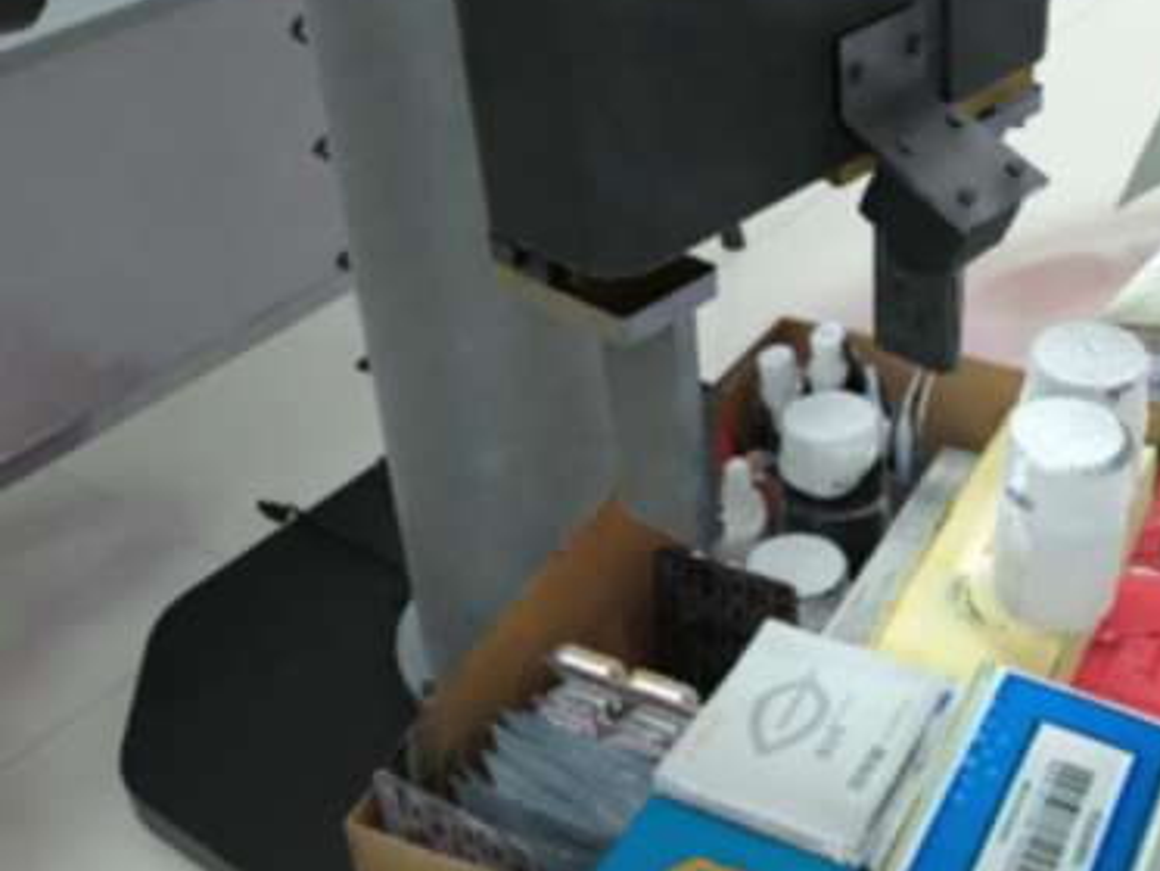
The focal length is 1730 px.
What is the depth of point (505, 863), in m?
0.43
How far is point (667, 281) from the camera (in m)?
0.33
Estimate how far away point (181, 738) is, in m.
1.10
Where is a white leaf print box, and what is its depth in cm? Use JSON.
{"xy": [816, 757], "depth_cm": 47.3}
